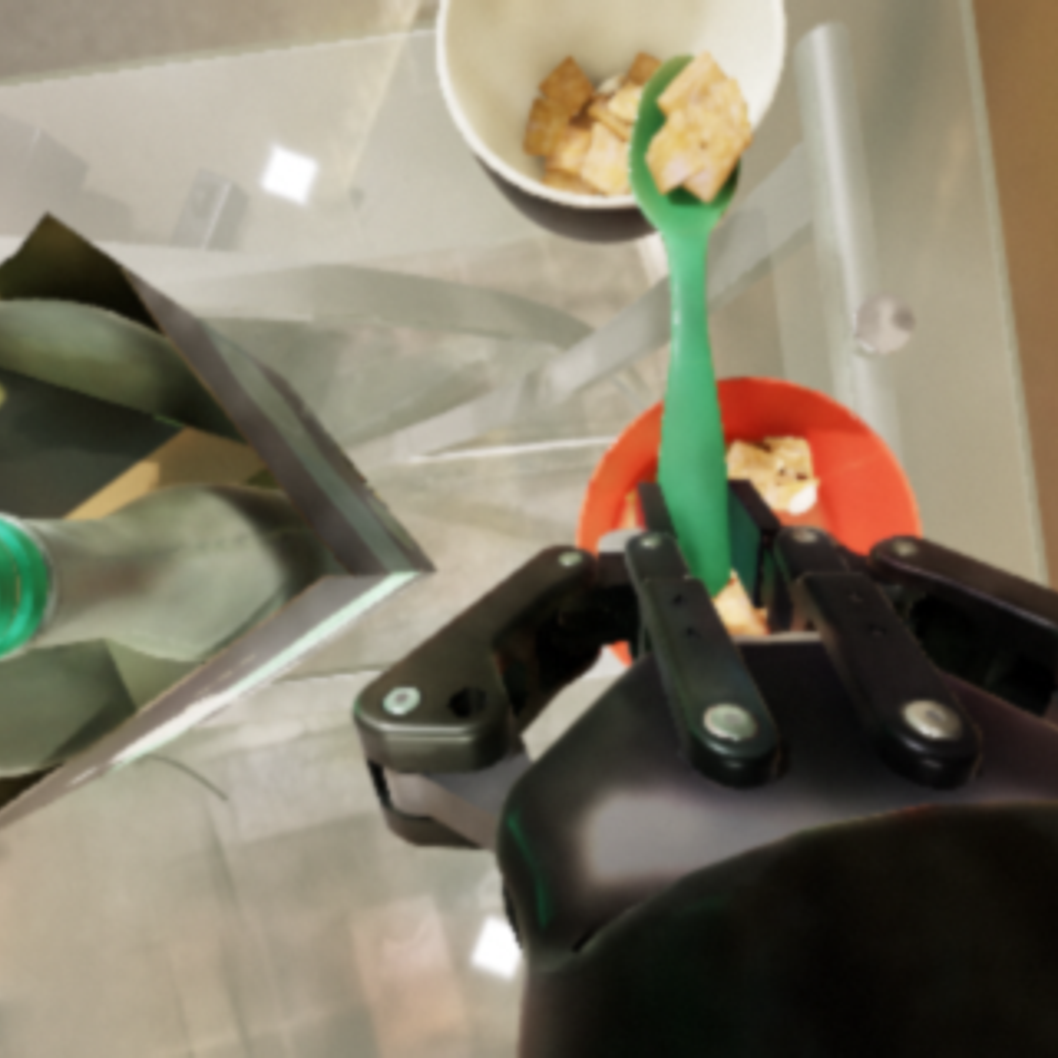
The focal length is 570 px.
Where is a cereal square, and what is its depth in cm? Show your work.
Position in the image: (699, 133)
Edges: (671, 115), (736, 165)
Span in pixels = sqrt((736 - 671)^2 + (165 - 115)^2) = 82 px
Real span: about 2.4 cm
Distance = focal length * real span / span in pixels = 570 * 2.4 / 82 = 16.7 cm
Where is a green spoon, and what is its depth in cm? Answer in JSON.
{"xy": [682, 223], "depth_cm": 16.8}
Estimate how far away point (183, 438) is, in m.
0.14
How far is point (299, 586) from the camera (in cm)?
15.6
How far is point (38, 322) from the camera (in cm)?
13.1
